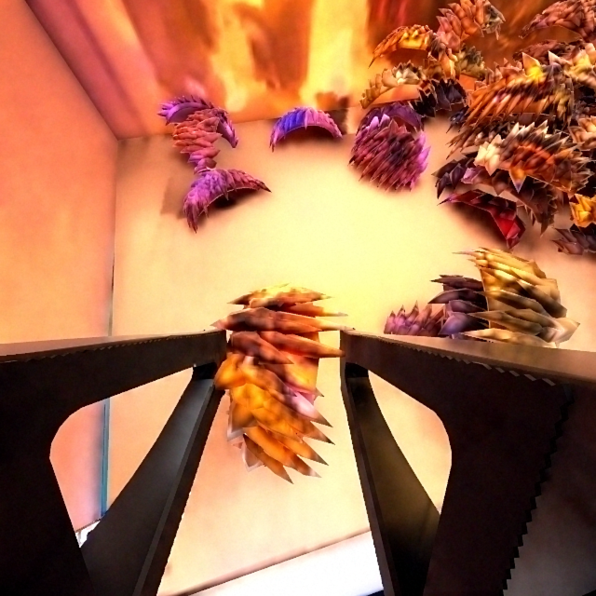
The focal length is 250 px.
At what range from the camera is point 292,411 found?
2.69 inches

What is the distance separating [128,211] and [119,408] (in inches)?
5.83

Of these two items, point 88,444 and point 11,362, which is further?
point 88,444

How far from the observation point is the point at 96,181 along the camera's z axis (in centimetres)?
18.7

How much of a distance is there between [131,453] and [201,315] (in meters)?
0.08

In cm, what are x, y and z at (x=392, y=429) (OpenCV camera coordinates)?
(5.1, 7.2, 13.4)

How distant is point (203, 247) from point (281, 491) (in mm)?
160

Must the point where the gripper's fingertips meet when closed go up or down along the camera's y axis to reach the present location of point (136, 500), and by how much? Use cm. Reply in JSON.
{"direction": "down", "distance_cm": 2.4}

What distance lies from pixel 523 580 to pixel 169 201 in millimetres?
242

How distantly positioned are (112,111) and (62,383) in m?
0.29

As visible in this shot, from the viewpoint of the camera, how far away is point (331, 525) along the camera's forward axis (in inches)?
4.62

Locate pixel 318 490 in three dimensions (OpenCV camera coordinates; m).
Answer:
(0.010, 0.096, 0.123)

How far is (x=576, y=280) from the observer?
6.79 inches

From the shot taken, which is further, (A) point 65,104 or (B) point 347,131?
(B) point 347,131

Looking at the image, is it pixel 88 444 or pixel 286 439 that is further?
pixel 88 444

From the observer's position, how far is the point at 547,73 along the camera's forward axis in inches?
5.60

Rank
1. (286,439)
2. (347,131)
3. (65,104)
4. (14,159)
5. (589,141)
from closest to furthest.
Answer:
(286,439) → (14,159) → (589,141) → (65,104) → (347,131)

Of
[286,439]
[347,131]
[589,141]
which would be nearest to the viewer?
[286,439]

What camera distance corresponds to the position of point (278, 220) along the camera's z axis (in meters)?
0.19

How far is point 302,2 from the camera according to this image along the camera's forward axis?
0.601 ft

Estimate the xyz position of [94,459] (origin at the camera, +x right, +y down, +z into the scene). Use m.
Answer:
(-0.108, 0.085, 0.131)

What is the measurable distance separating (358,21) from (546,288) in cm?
25.0

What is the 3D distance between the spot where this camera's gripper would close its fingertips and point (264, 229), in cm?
12.7

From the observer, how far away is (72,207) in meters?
0.16

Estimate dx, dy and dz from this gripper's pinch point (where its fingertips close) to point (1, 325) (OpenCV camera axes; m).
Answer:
(-0.117, -0.006, 0.015)

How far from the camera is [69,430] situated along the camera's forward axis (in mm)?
120

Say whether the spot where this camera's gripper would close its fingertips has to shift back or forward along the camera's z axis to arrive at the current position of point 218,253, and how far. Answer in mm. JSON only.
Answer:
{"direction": "forward", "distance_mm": 95}
